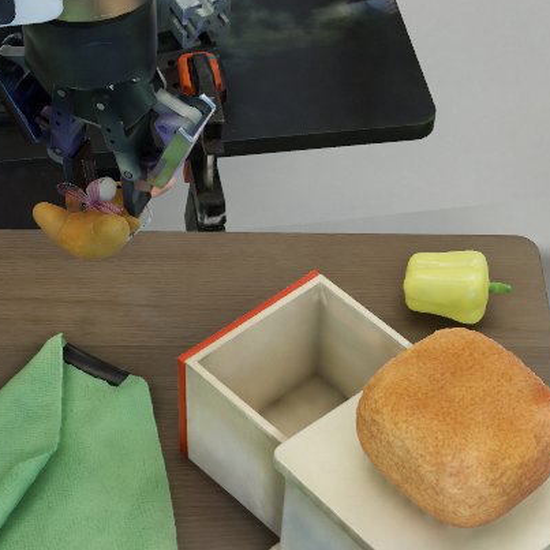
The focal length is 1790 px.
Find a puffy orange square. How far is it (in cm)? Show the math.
Pixel: (440, 401)
Opposite edges: (393, 358), (530, 495)
Size in the image = sqrt((530 - 393)**2 + (495 - 358)**2) = 194 px
True size ~ 10.7 cm
Depth = focal length * true size / size in the image = 1790 * 10.7 / 194 = 98.7 cm
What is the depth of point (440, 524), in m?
0.996
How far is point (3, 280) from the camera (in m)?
1.220
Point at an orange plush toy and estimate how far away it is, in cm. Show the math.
Pixel: (107, 229)
Opposite edges: (61, 182), (122, 245)
Size in the image = sqrt((122 - 61)**2 + (245 - 182)**2) = 88 px
True size ~ 5.5 cm
Depth = focal length * true size / size in the image = 1790 * 5.5 / 88 = 111.9 cm
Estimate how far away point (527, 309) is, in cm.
127.0
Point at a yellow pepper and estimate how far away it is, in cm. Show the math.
Pixel: (444, 294)
Opposite edges: (403, 287), (511, 287)
Size in the image = 511 - 403 = 108 px
True size ~ 7.4 cm
Depth = focal length * true size / size in the image = 1790 * 7.4 / 108 = 122.6 cm
